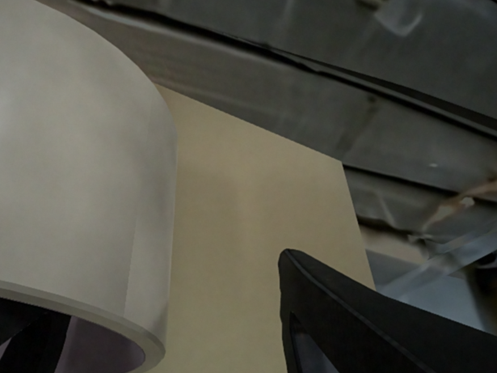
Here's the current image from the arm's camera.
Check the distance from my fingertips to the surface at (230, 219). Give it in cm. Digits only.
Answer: 6.0
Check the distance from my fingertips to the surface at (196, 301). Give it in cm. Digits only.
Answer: 3.8
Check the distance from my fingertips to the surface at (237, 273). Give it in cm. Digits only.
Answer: 5.1
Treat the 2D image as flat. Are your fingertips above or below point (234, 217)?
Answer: below
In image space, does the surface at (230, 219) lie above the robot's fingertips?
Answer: yes
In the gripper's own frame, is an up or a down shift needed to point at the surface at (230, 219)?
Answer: down
